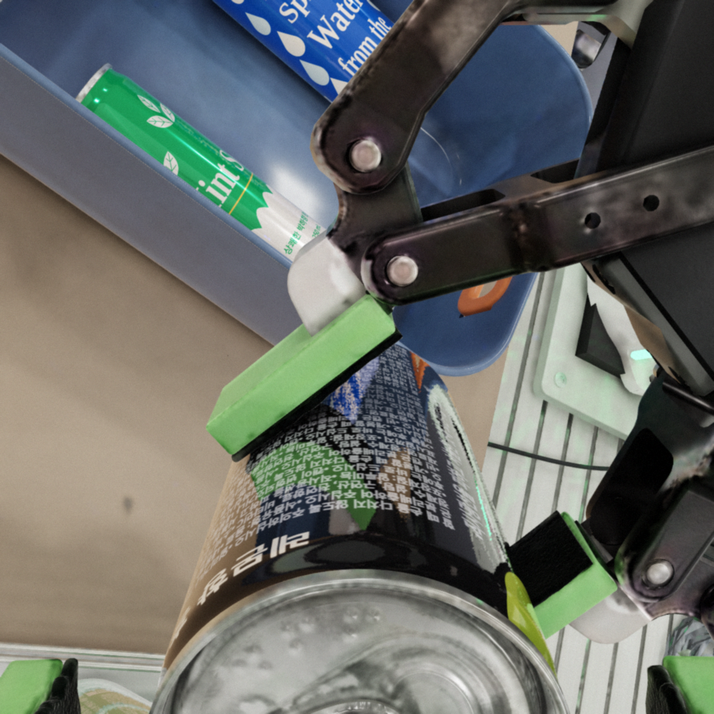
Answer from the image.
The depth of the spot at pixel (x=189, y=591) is 11.7 cm.
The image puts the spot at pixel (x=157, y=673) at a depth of 36.4 cm.
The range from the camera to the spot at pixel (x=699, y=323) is 13.9 cm.
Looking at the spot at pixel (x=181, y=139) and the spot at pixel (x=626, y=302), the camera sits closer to the spot at pixel (x=626, y=302).
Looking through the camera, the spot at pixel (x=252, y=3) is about 41.6 cm away.
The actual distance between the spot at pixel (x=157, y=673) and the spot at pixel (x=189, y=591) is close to 27.5 cm.
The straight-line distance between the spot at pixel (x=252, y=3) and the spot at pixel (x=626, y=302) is 33.6 cm.
